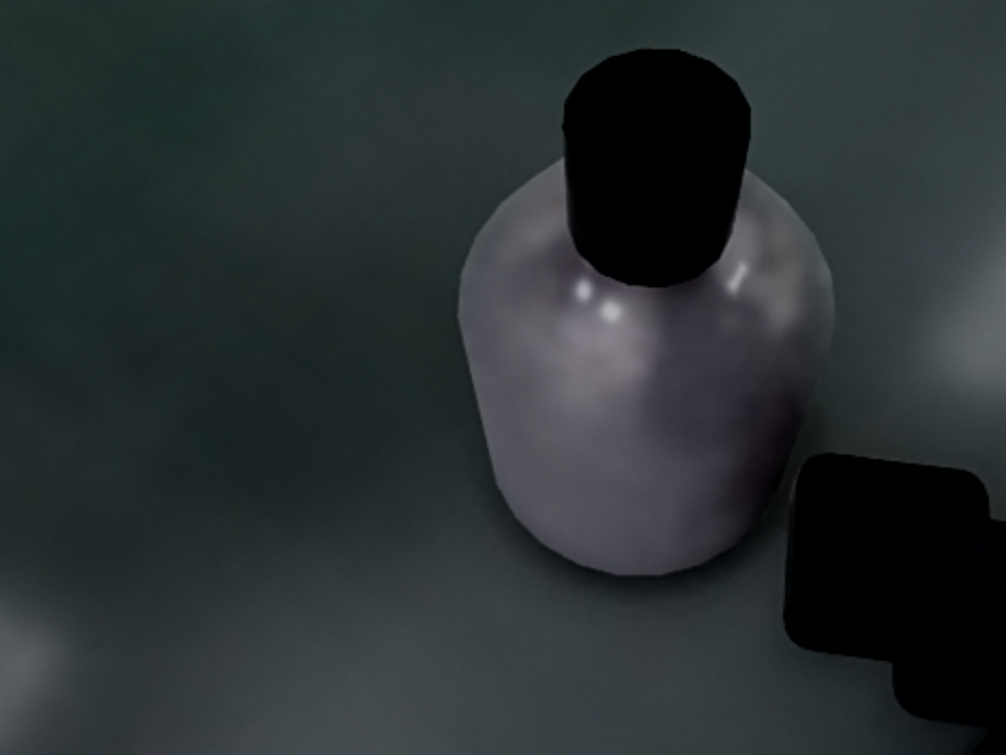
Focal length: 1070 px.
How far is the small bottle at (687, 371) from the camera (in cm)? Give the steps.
Real size ≈ 7.6 cm
Edge pixels: (468, 361), (818, 377)
Apparent size = √((818 − 468)² + (377 − 361)²) = 350 px
Depth = focal length × real size ÷ apparent size = 1070 × 7.6 ÷ 350 = 23.2 cm
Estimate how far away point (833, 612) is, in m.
0.26
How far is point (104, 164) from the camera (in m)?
0.38
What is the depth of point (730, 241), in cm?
21.6
